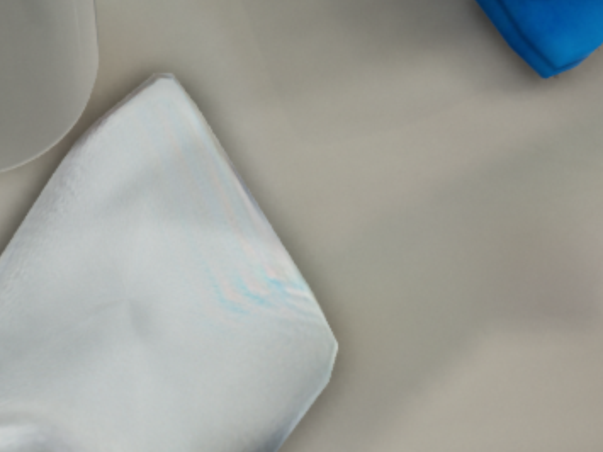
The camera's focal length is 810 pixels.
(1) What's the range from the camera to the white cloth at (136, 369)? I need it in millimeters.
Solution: 216
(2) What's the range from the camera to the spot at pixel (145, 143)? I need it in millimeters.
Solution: 251
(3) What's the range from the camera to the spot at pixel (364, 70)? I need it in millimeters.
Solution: 291
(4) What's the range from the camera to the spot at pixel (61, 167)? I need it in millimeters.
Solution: 248
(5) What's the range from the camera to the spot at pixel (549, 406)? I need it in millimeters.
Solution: 269
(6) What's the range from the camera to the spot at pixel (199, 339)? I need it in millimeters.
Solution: 230
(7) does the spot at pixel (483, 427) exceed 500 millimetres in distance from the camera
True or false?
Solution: False.
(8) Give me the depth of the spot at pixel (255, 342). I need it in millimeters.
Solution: 236
